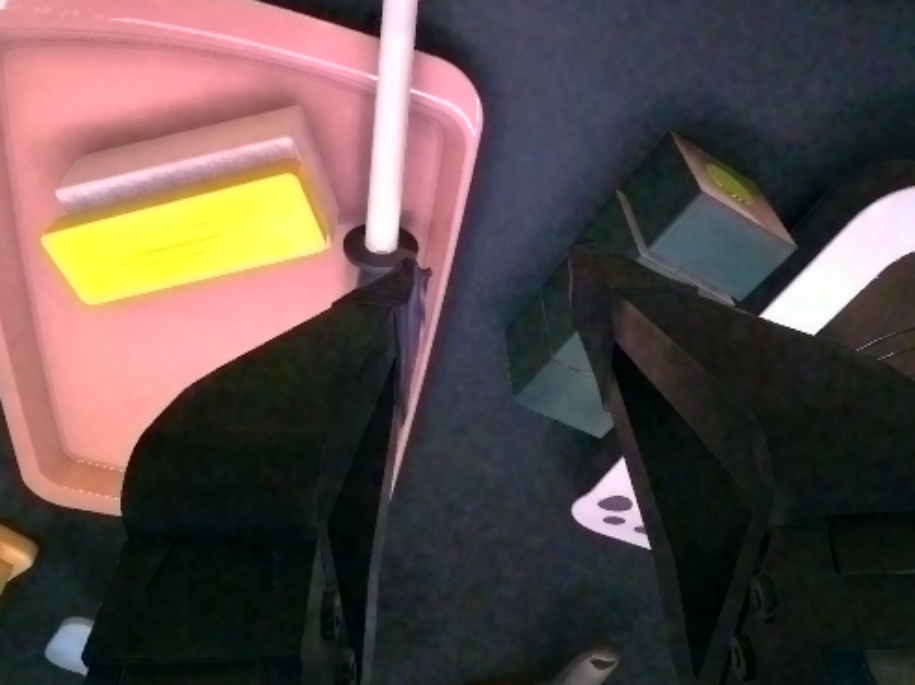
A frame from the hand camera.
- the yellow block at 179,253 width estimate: 1 inch
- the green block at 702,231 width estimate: 2 inches
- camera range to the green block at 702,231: 8 inches
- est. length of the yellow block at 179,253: 3 inches
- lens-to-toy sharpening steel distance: 9 inches
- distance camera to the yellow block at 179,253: 8 inches
